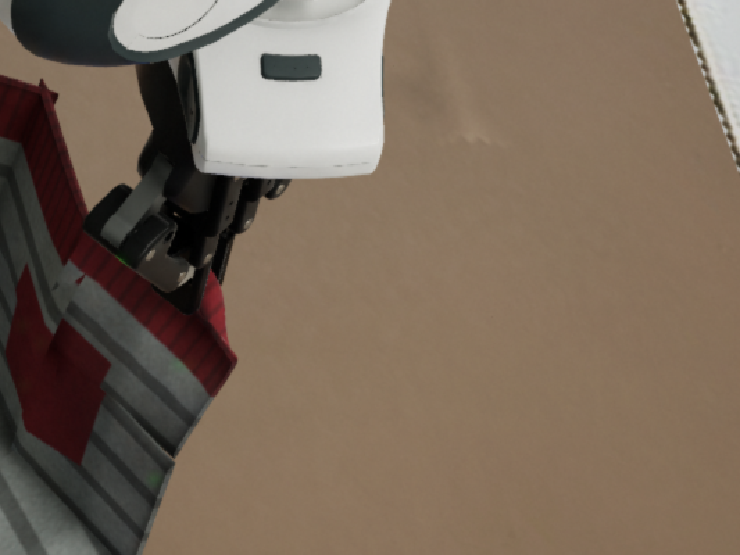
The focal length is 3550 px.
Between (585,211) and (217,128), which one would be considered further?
(585,211)

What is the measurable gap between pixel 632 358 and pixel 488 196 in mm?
117

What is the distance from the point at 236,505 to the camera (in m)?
1.64

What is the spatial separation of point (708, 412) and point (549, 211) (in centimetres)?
14.0

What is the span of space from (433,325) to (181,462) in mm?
175

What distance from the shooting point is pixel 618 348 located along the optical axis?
1.79m

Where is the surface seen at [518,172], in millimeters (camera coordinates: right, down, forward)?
(78, -55, 1853)

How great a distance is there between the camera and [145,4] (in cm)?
111.5

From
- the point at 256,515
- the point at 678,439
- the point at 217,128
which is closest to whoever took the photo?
the point at 217,128

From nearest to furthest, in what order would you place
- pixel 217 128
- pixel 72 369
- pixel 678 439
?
pixel 217 128
pixel 72 369
pixel 678 439

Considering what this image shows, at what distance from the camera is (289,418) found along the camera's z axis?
1688mm

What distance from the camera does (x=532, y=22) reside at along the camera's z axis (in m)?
1.93

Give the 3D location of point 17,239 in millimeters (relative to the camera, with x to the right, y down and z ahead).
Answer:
(-148, -16, 1489)

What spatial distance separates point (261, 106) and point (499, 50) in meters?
0.72

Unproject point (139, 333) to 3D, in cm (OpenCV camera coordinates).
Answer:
(-9.3, 2.3, 143.3)

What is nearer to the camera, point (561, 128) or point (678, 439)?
point (678, 439)

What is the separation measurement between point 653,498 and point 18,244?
0.40 meters

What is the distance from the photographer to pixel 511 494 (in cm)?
170.4

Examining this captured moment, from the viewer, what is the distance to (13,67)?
177.9 cm

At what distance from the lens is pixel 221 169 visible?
1203mm

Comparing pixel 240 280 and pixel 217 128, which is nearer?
pixel 217 128

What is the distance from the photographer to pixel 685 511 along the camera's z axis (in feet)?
5.69

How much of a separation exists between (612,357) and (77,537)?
366 millimetres
